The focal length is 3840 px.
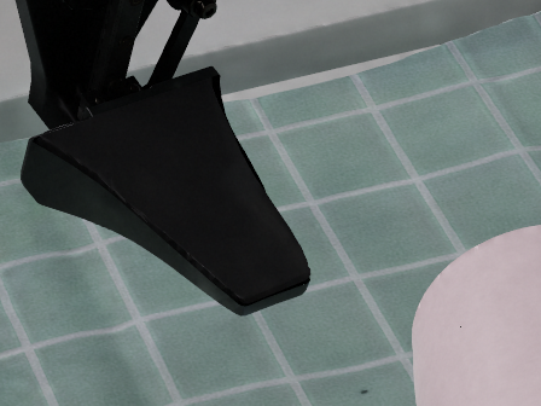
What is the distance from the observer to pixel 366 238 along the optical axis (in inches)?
52.33

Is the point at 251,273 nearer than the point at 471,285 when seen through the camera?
No

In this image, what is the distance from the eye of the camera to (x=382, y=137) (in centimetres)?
138.0

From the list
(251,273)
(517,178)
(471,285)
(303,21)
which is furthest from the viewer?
(303,21)

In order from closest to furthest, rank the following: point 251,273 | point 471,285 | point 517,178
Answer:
point 471,285, point 251,273, point 517,178

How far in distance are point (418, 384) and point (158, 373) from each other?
0.441 metres

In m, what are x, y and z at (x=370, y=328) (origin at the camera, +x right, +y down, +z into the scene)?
(0.033, 0.042, 1.288)

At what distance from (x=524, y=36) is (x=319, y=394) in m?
0.224

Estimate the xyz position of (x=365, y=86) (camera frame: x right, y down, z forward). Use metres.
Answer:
(0.035, -0.043, 1.406)

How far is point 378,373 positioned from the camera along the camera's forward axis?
4.159 feet

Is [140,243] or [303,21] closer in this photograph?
[140,243]

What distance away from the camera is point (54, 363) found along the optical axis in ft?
4.187

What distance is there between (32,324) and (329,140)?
146mm

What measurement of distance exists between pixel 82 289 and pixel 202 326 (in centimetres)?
4.8

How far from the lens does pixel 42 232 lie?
1337 mm

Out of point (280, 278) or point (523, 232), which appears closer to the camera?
point (523, 232)

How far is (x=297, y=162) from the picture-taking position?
136.9 cm

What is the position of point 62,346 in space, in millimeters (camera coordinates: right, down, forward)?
(-69, 48, 1283)

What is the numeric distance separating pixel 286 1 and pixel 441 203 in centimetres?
14.7

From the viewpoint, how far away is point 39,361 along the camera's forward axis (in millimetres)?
1277

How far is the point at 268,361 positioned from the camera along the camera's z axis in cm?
127.2

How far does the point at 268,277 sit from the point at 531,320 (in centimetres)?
11.0

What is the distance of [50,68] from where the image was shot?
0.937 metres
